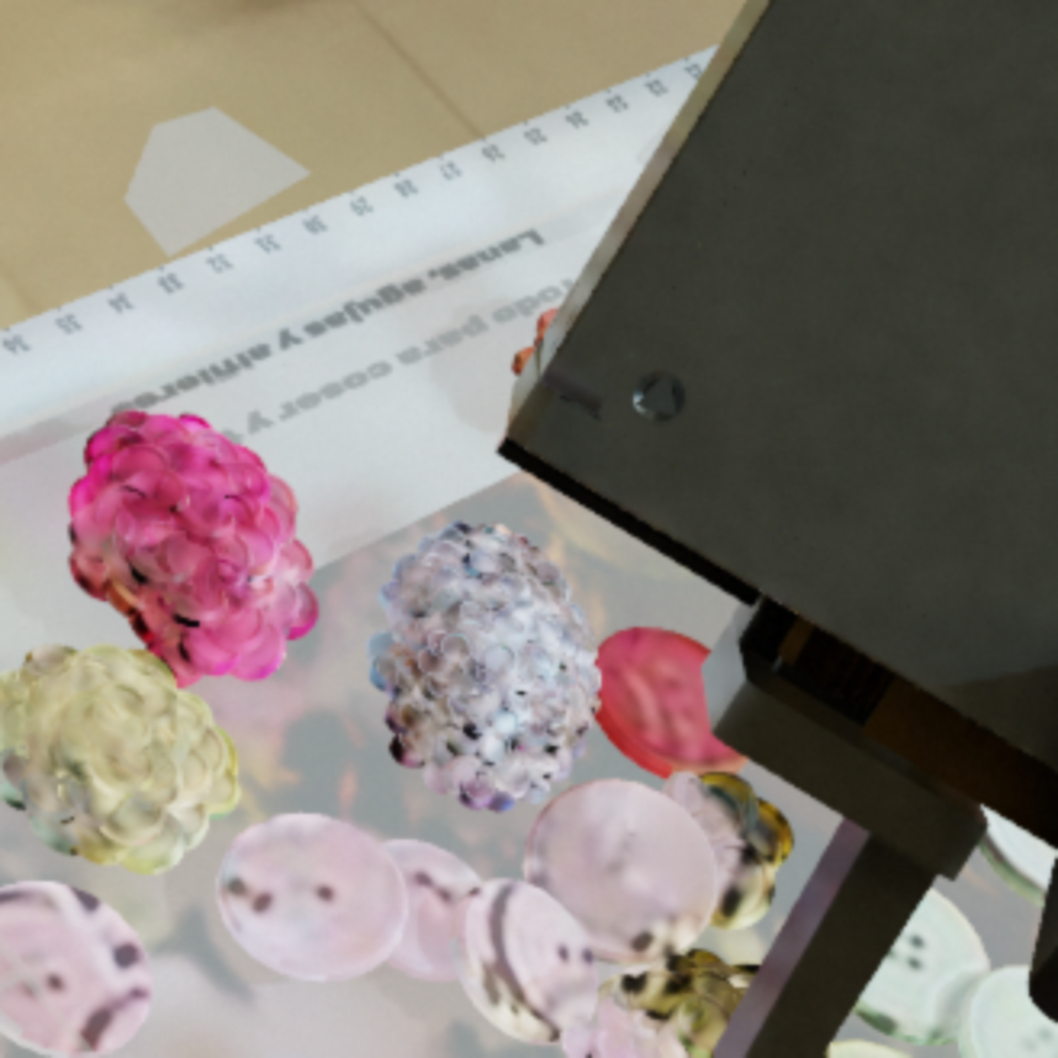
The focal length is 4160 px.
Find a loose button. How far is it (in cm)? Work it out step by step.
Pixel: (641, 879)
Endpoints: (561, 794), (691, 942)
Size in the image = sqrt((691 - 561)**2 + (942 - 794)**2) = 197 px
Actual size ~ 2.5 cm
Distance = focal length * actual size / size in the image = 4160 * 2.5 / 197 = 52.8 cm
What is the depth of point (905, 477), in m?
0.371
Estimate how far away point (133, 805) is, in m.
0.503
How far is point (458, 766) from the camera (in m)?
0.531
